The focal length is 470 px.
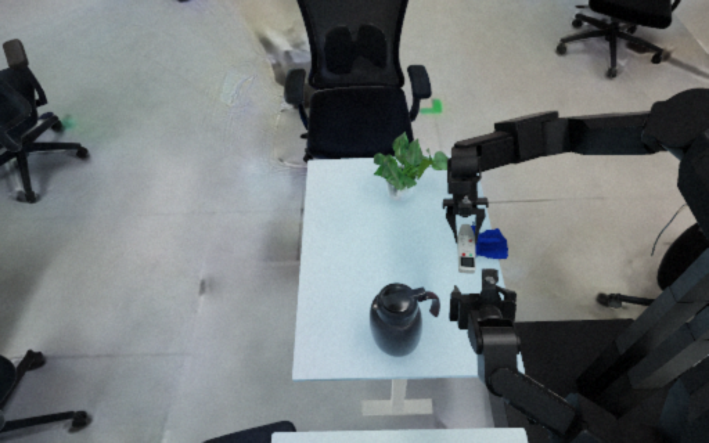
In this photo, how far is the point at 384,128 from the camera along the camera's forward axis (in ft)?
7.26

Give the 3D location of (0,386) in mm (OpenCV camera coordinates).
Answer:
(-1143, 535, 1513)

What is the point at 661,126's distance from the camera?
0.90 metres

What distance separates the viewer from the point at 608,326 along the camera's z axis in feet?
5.81

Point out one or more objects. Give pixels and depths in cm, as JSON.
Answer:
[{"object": "white remote control", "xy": [467, 233], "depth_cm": 111.7}, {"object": "office chair", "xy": [13, 378], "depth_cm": 155.9}, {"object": "green plant", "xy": [399, 191], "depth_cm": 151.2}, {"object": "dark grey thermos jug", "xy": [393, 330], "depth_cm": 110.7}]

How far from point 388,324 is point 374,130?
50.52 inches

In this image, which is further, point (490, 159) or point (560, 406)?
point (490, 159)

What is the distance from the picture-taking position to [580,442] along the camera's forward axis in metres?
0.75

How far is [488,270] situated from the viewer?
85.8cm

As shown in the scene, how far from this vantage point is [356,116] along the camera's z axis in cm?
226.8

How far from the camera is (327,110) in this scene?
229.4cm

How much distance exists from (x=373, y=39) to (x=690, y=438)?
199.3 centimetres

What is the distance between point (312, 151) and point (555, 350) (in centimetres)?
131.3

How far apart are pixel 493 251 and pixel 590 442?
0.72m

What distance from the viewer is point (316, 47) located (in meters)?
2.27

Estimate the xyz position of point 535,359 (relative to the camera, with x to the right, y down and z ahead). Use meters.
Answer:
(0.660, 0.503, 1.709)

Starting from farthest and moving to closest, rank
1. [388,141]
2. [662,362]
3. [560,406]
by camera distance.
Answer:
[388,141] > [662,362] > [560,406]

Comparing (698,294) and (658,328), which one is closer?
(698,294)
